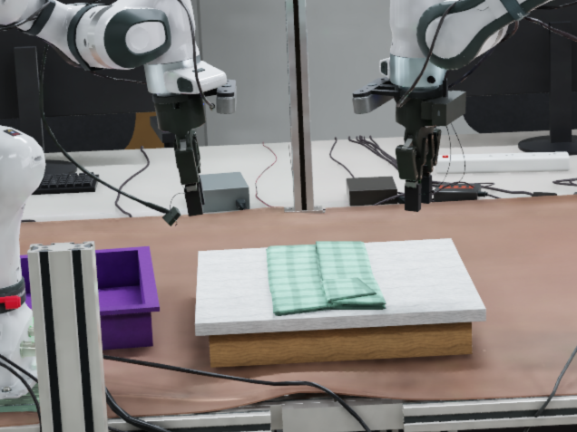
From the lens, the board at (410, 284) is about 2.98 m away.
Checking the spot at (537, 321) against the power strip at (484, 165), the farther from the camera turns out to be the power strip at (484, 165).
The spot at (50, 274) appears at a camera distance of 2.26 m.
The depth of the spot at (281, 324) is 2.83 m.
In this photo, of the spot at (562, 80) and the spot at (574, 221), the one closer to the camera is the spot at (574, 221).
